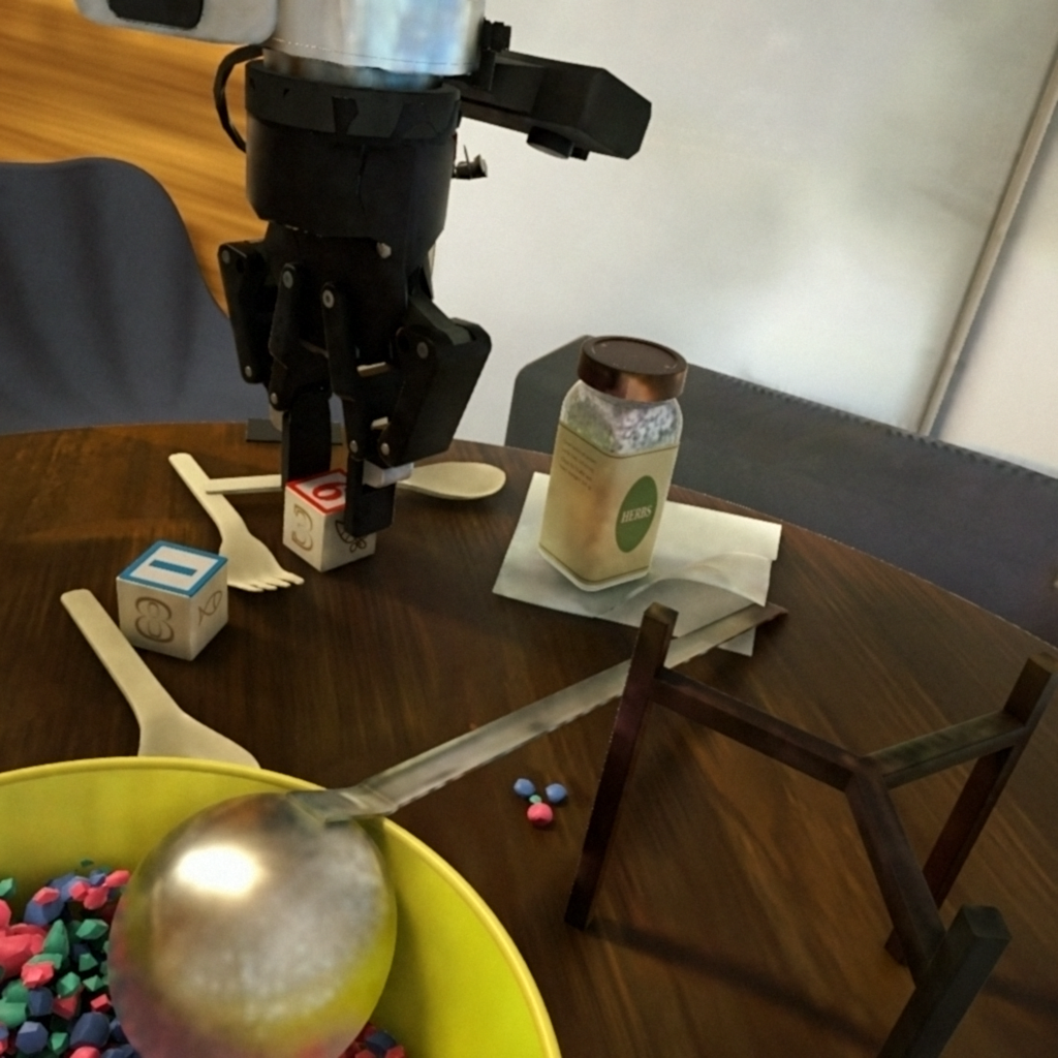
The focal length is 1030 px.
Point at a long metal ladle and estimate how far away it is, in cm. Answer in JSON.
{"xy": [315, 929], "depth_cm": 20.3}
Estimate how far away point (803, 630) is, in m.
0.458
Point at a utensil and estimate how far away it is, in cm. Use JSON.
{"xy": [486, 483], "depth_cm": 52.8}
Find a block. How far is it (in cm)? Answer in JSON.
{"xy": [193, 608], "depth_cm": 37.0}
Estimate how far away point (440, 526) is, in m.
0.492
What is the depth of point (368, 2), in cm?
31.4
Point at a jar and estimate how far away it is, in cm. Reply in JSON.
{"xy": [603, 493], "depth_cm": 43.1}
